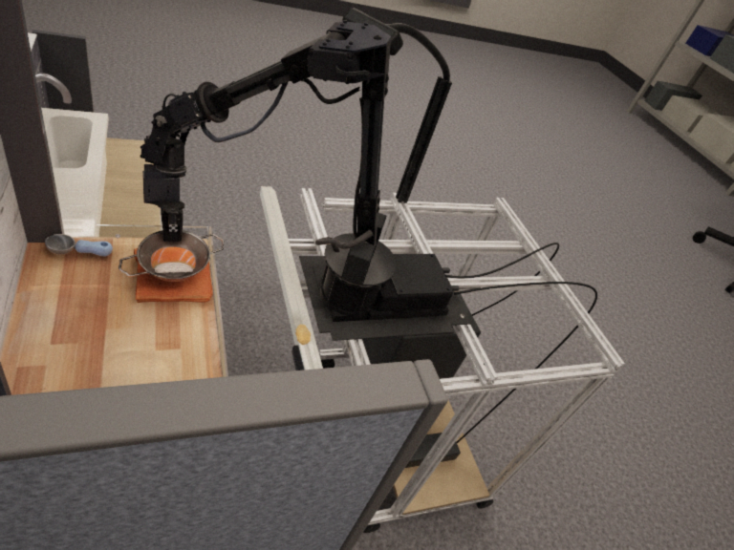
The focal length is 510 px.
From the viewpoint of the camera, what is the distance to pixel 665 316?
2.046 meters

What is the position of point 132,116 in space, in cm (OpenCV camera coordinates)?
(-96.1, -64.8, 210.5)

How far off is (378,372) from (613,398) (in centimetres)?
148.1

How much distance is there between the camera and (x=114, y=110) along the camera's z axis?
2107mm

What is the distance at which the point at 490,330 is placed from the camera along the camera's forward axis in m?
1.730

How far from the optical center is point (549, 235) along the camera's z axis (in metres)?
2.264

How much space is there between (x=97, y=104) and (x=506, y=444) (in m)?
2.012

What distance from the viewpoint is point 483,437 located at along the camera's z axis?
141.5 cm

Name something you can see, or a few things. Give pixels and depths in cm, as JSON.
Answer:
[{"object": "scoop", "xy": [101, 248], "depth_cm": 73.7}, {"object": "silver bowl", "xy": [202, 252], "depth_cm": 75.0}]

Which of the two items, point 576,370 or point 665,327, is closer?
point 576,370

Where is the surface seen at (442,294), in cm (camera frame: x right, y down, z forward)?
(11.6, 3.0, 78.4)

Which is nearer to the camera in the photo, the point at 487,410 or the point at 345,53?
the point at 345,53

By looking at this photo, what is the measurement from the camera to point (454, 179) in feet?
7.913

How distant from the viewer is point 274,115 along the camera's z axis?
2.416 m

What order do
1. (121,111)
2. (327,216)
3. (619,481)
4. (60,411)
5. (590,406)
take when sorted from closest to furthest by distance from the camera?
(60,411) < (619,481) < (590,406) < (327,216) < (121,111)

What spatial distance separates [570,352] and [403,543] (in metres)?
0.916

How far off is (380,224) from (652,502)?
1.228 m

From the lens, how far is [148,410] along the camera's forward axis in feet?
1.161
